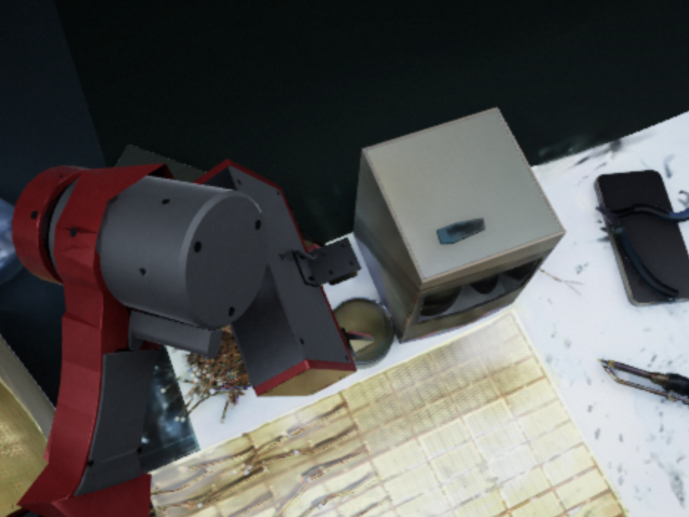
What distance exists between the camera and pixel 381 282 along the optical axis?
0.708m

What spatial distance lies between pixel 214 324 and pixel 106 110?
61.7 cm

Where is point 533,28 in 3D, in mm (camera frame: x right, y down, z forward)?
(245, -297, 896)

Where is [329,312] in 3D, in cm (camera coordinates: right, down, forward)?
(-1.1, 3.9, 49.9)

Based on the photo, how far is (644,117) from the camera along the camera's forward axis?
33.30 inches

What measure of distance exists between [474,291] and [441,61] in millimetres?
311

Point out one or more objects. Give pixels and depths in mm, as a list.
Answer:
- large box (404, 237): 576 mm
- dark handled pliers (666, 290): 731 mm
- dark phone (667, 256): 758 mm

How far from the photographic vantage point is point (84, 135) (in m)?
0.810

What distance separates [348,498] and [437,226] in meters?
0.277

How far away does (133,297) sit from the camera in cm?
28.8

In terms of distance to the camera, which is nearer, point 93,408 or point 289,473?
point 93,408

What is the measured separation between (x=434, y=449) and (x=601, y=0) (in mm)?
635

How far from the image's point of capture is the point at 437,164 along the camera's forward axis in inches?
23.79

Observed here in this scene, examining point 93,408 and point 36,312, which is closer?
point 93,408

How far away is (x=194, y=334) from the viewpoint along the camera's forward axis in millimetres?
292

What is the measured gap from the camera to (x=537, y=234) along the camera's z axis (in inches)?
22.85

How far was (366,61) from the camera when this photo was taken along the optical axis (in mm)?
866

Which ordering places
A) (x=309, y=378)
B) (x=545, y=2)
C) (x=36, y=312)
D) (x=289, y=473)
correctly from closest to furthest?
(x=309, y=378), (x=289, y=473), (x=36, y=312), (x=545, y=2)
